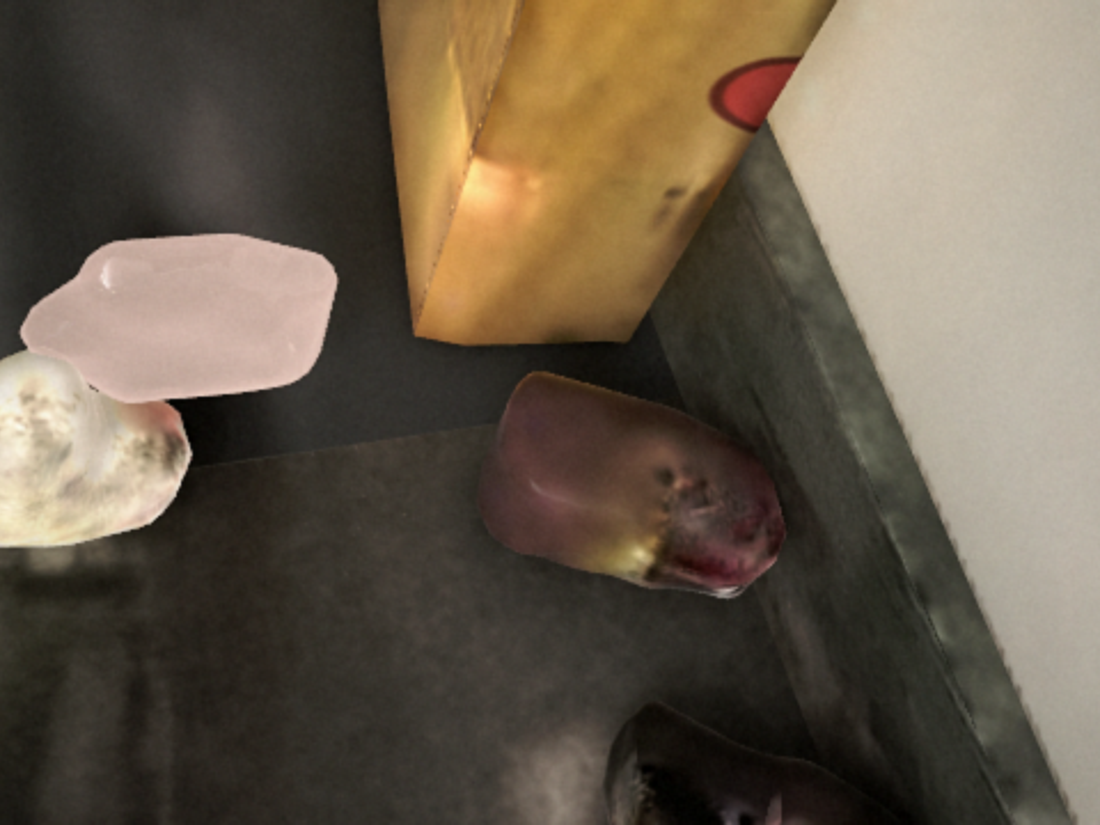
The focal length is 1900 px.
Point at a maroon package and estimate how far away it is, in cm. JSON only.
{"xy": [670, 475], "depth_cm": 64.5}
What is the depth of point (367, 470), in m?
0.686
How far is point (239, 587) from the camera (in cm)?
65.0
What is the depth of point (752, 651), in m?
0.689
